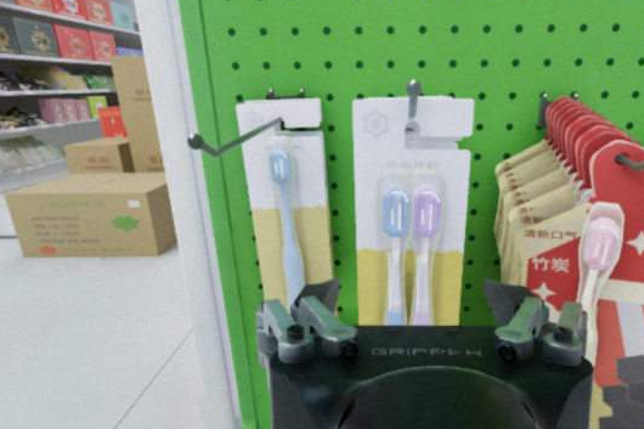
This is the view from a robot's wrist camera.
- The gripper tips — how far from the spot at pixel (547, 38)?
- 0.227 m, roughly.
